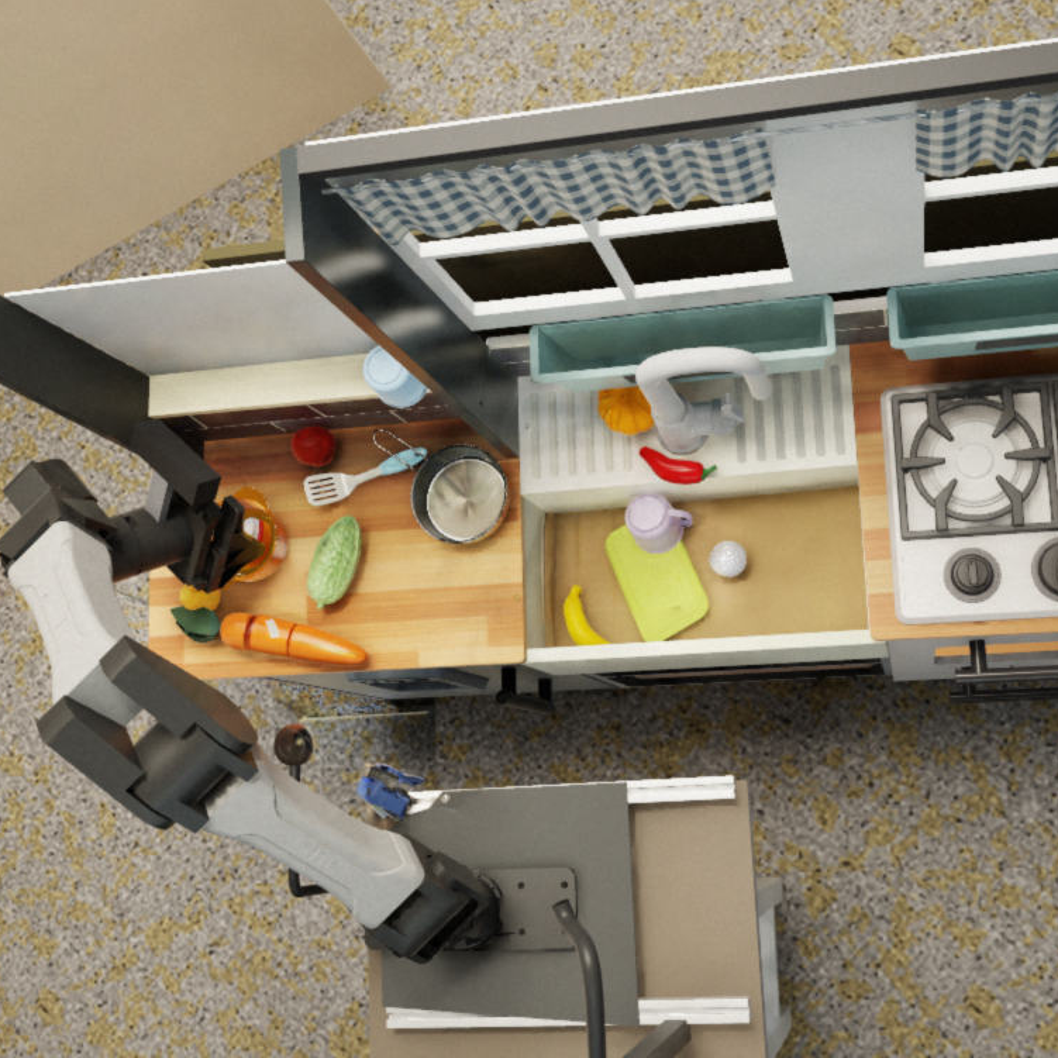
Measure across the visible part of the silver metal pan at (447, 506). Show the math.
True span: about 8.7 cm
Edge pixels: (410, 495), (488, 452)
Span in pixels = sqrt((488 - 410)^2 + (495 - 452)^2) = 89 px
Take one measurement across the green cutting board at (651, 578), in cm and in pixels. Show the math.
True span: about 7.5 cm
Edge pixels: (622, 592), (691, 561)
Span in pixels = sqrt((691 - 622)^2 + (592 - 561)^2) = 76 px
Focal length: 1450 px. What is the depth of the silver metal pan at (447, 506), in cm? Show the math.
Distance from the camera = focal length * true span / span in pixels = 1450 * 8.7 / 89 = 141.7 cm
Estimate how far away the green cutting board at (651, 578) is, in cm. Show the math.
Distance from the camera = focal length * true span / span in pixels = 1450 * 7.5 / 76 = 143.1 cm
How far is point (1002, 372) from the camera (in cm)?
131.3
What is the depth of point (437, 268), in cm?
114.0
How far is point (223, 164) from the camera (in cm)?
210.9
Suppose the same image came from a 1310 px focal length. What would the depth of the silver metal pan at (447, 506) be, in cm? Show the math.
Distance from the camera = focal length * true span / span in pixels = 1310 * 8.7 / 89 = 128.1 cm
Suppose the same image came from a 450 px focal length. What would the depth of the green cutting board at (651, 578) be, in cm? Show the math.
Distance from the camera = focal length * true span / span in pixels = 450 * 7.5 / 76 = 44.4 cm
